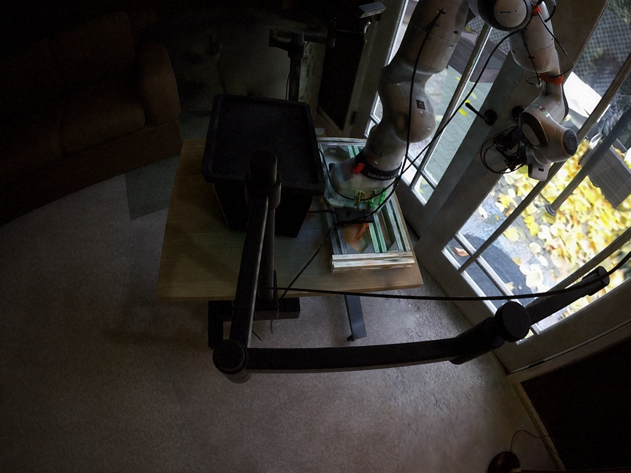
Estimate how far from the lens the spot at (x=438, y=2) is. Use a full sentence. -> The camera is separated from the spot at (x=438, y=2) by 1.5 feet.
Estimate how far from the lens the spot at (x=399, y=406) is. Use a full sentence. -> The camera is separated from the spot at (x=399, y=406) by 4.2 feet.
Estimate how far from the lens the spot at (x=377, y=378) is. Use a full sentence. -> The camera is separated from the spot at (x=377, y=378) by 4.4 feet.
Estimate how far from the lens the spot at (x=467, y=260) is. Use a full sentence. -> The camera is separated from the spot at (x=467, y=260) by 4.6 feet.
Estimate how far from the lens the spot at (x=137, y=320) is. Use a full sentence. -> The camera is separated from the spot at (x=137, y=320) by 4.4 feet.
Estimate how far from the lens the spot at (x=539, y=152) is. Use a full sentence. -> The camera is separated from the spot at (x=539, y=152) by 2.4 feet.
